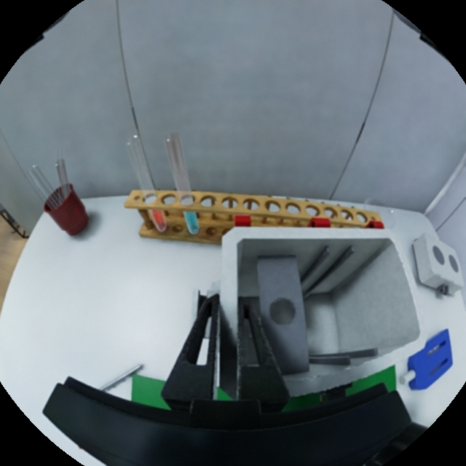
The distance separating the dark red cup at pixel (75, 212) from the fingertips is 366 millimetres.
In this image, the depth of the test tube at pixel (142, 170) is roughly 204 millimetres.
The horizontal offset in the image from the tool tip to the test tube at pixel (142, 170) is 107 millimetres to the left.
